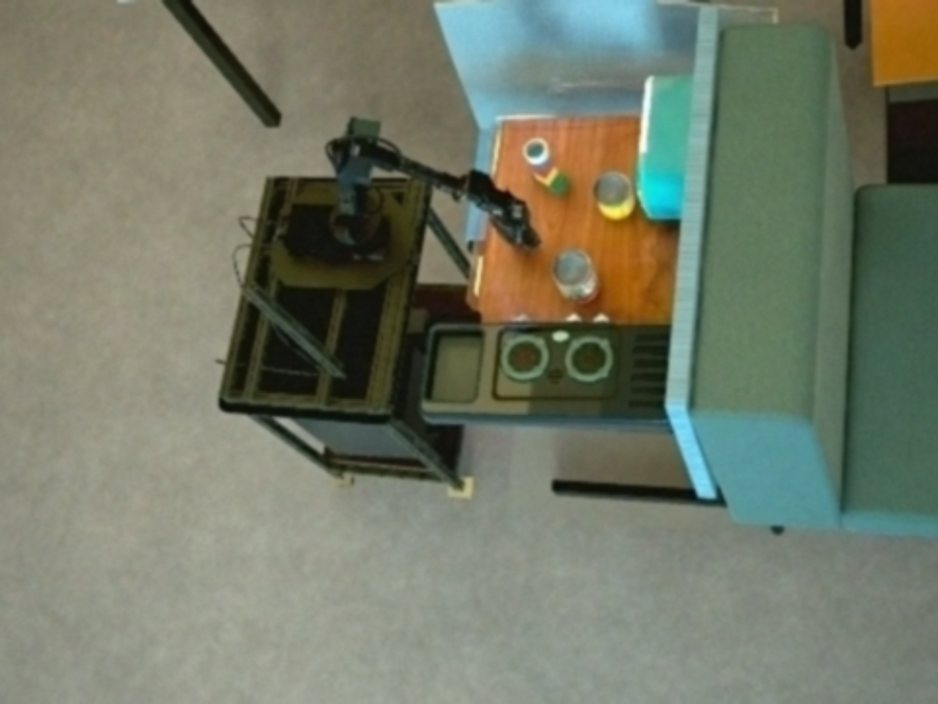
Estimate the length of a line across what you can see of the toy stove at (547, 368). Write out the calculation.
Real span ~ 18.2 cm
Opposite edges: (545, 426), (549, 323)
Span in pixels = sqrt((549 - 545)**2 + (426 - 323)**2) = 103 px
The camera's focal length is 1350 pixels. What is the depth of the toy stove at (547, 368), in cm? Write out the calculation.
Distance = focal length * real span / span in pixels = 1350 * 18.2 / 103 = 238.5 cm
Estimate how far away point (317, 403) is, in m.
2.474
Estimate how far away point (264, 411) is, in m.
2.550
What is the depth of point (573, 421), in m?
2.270
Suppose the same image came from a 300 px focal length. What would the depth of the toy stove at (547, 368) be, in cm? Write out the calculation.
Distance = focal length * real span / span in pixels = 300 * 18.2 / 103 = 53.0 cm
